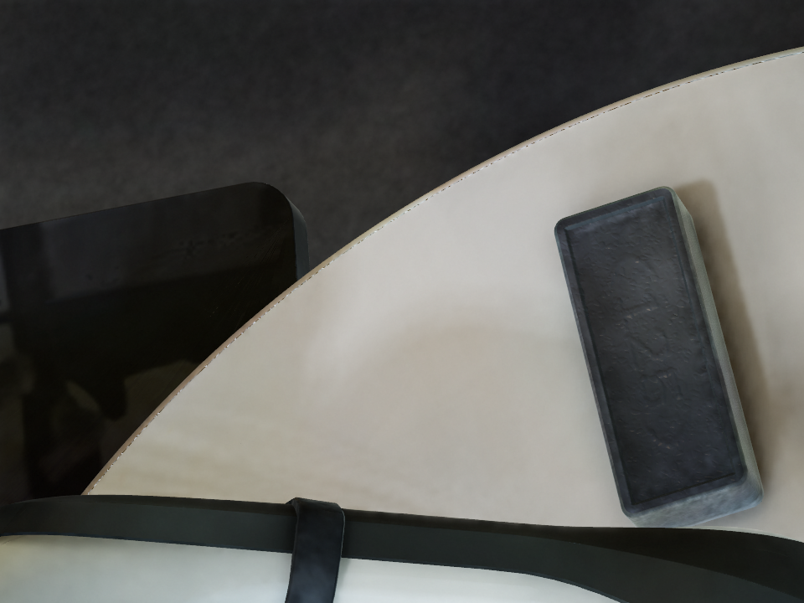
Hey, how wide's the dark grey block?
A: 0.3 ft
B: 0.6 ft
C: 0.2 ft
C
From the image, estimate how long the dark grey block really is.
A: 0.4 ft
B: 0.2 ft
A
